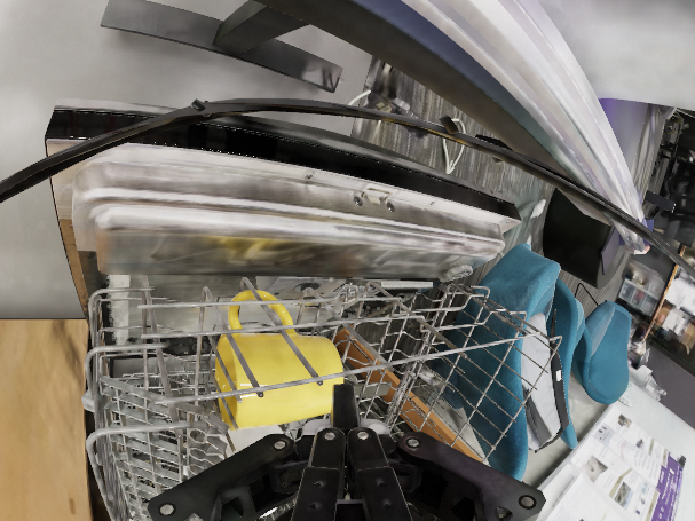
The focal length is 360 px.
From where the picture was taken, the dishwasher rack at [102, 400] is about 181 mm away.
From the viewpoint of this photo, the point at [12, 95] is 469 mm away.
The point at [286, 465] has a depth from the camera of 111 mm.
Along the camera's viewing axis, the point at [353, 516] is 86 mm out.
Of the point at [164, 317] and the point at [543, 189], the one with the larger depth is the point at [543, 189].
Relative to the camera, the point at [37, 31] sits at a depth of 443 mm.
The z-distance from the camera to the point at [300, 290] is 468 mm.
